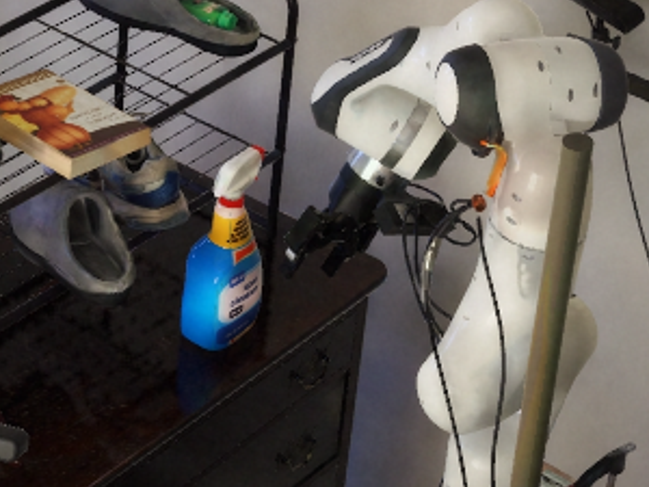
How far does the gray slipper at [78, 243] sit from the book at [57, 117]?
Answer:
0.17 metres
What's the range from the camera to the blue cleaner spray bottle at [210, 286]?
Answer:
3.78 metres
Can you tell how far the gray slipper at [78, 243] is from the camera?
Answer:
3.72 metres
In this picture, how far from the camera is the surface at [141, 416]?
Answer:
3.72 metres
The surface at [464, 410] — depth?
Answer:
3.26 metres
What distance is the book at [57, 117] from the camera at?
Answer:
3.64 metres
